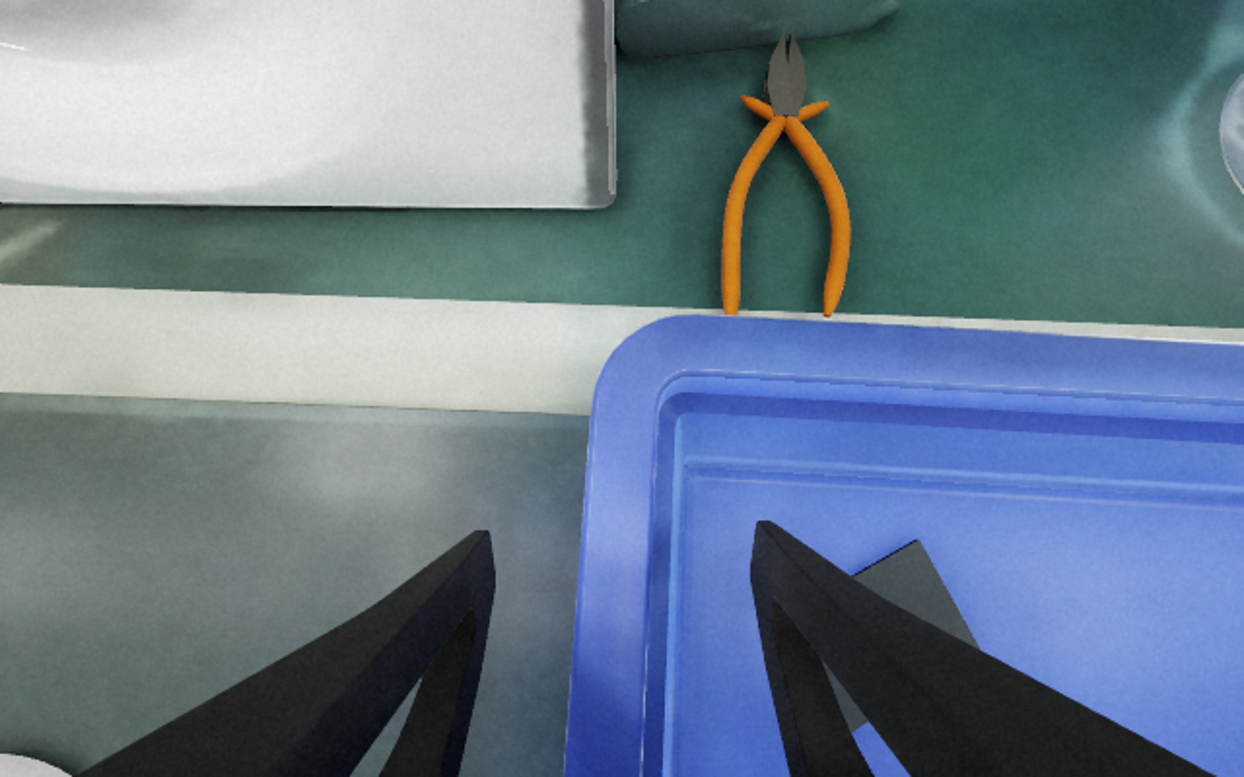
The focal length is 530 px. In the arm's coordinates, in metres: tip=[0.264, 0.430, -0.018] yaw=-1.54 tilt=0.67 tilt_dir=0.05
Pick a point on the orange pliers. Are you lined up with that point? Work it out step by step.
Orange pliers: at (784, 80)
Spot straight below the gripper: (623, 539)
Error right in the image ~ 0.055 m
Error up in the image ~ 0.154 m
Image right, in the arm's axes = (cos(yaw), sin(yaw)) = (cos(-1.54), sin(-1.54)) = (0.031, -1.000)
Image up, in the arm's axes = (-sin(yaw), cos(yaw)) = (1.000, 0.031)
Move = error right * image right + error up * image up = 0.055 * (0.031, -1.000) + 0.154 * (1.000, 0.031) = (0.156, -0.050) m
Target = tip + move = (0.264, 0.430) + (0.156, -0.050) = (0.420, 0.380) m
Length of the move = sqrt(0.156**2 + (-0.050)**2) = 0.164 m
Lined up (within 0.02 m)? 0.164 >= 0.02, so no
